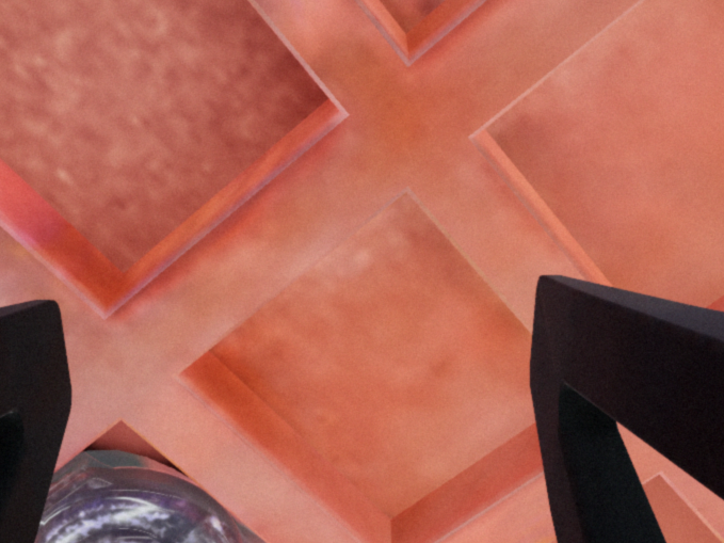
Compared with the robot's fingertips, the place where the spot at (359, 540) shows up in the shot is lower.
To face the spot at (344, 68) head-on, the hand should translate 0cm right and 2cm up.
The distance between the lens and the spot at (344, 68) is 14cm.
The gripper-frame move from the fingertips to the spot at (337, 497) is 0cm right, 7cm down and 6cm forward.
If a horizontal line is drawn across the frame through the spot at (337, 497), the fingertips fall above it.
